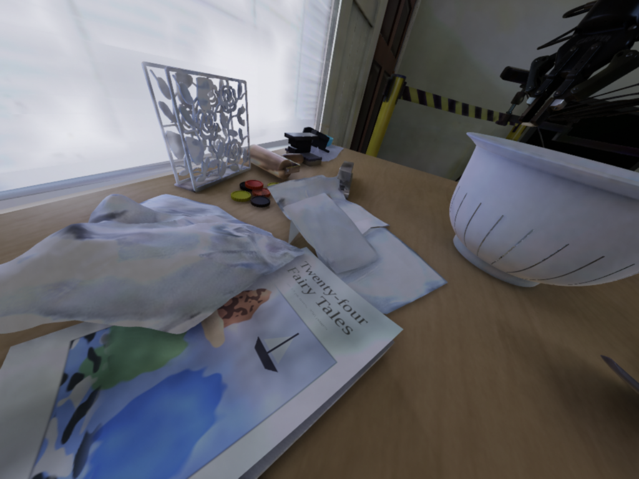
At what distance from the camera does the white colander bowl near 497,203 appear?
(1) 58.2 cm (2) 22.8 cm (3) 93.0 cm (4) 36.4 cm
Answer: 2
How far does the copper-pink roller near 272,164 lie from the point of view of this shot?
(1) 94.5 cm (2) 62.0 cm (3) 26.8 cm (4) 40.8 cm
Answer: 4
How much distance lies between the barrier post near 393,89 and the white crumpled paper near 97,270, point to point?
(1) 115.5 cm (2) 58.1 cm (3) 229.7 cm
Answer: 1
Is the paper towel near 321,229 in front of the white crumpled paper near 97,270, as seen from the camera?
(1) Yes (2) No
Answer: 2
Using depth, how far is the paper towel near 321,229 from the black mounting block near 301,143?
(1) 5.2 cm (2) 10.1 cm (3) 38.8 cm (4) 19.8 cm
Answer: 3
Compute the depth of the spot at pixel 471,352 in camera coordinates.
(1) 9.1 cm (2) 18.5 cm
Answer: 2
